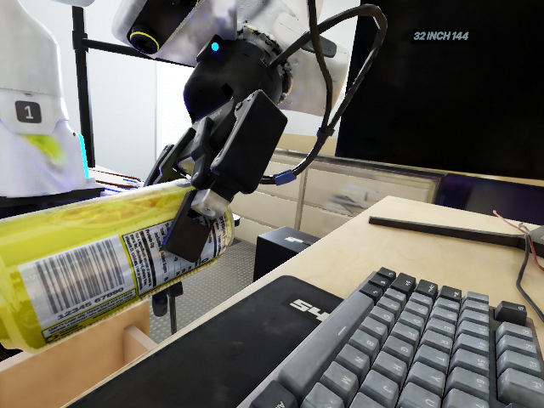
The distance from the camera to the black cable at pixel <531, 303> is 0.30 m.
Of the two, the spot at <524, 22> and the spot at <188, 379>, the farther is the spot at <524, 22>.
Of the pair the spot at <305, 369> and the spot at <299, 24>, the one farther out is the spot at <299, 24>.
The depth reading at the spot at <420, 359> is 0.17 m.
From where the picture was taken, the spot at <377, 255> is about 0.40 m away.
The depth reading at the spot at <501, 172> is 0.52 m.
